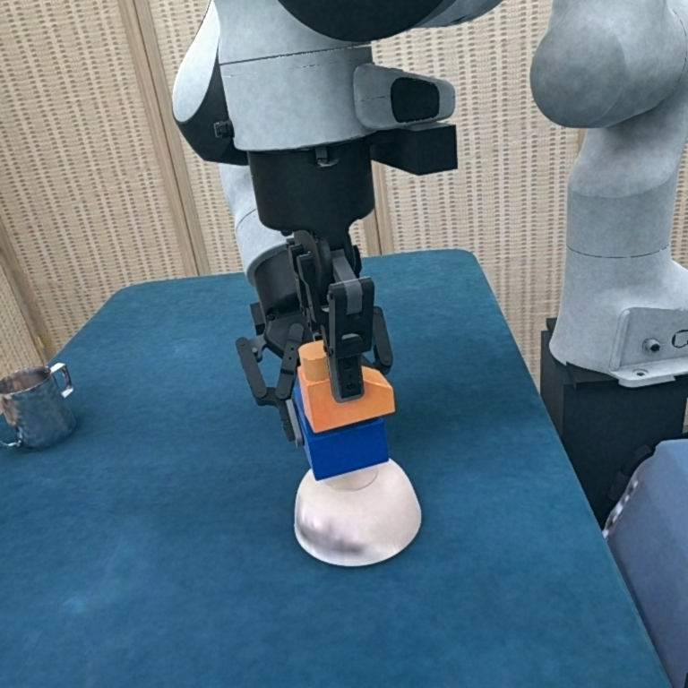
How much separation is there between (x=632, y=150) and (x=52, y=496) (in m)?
0.720

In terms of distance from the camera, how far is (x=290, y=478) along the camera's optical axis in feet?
2.078

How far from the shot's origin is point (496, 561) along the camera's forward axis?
19.84 inches

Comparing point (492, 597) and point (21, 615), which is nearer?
point (492, 597)

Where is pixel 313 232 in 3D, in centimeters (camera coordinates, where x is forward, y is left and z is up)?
(36.8, 1.9, 6.7)

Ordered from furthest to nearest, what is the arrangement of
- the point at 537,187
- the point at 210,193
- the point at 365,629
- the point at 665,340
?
1. the point at 210,193
2. the point at 537,187
3. the point at 665,340
4. the point at 365,629

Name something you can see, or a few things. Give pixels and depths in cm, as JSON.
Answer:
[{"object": "orange block", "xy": [316, 377], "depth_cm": 42.2}, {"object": "silver metal pitcher", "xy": [44, 401], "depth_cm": 73.1}]

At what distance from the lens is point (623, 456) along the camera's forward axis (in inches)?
29.95

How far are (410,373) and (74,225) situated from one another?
123.0 cm

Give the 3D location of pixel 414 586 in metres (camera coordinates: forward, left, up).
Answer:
(0.493, -0.057, -0.195)

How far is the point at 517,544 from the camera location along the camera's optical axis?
517 millimetres

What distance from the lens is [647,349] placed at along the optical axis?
687 millimetres

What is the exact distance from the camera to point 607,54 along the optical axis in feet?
1.715

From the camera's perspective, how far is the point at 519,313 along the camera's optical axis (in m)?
1.615

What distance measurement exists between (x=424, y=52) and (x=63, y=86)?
34.38 inches

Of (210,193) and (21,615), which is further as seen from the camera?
(210,193)

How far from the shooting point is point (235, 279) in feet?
3.904

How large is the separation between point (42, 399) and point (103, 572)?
0.875ft
